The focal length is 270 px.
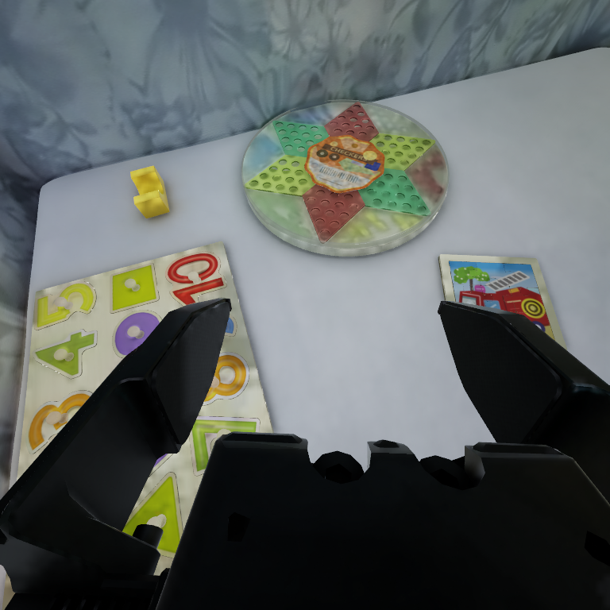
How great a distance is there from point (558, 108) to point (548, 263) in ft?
1.015

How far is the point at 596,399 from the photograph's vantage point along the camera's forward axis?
51 millimetres

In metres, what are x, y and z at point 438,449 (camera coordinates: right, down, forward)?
(0.118, 0.127, 0.233)

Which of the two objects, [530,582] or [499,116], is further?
[499,116]

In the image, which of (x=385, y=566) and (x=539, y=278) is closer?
(x=385, y=566)

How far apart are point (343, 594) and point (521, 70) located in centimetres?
72.4

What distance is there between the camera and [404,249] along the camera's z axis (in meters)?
0.319

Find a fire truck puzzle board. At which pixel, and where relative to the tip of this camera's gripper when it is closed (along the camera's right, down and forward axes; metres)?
(542, 288), offset (0.244, -0.018, 0.180)

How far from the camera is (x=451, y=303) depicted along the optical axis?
9.8 centimetres

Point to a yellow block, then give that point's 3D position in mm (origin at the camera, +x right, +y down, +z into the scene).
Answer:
[149, 205], at (-196, -126, 334)

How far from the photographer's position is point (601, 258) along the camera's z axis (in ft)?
1.003

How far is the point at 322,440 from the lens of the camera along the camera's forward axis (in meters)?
0.238

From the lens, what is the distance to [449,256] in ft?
1.007

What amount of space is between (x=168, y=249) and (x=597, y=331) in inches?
18.96

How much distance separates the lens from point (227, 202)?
35.8 cm

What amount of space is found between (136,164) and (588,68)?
2.534 ft

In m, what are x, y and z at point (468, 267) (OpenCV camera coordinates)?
(0.185, -0.043, 0.300)

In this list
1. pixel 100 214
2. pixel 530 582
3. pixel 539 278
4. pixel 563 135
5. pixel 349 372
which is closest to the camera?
pixel 530 582

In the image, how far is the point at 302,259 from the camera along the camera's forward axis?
1.042 ft
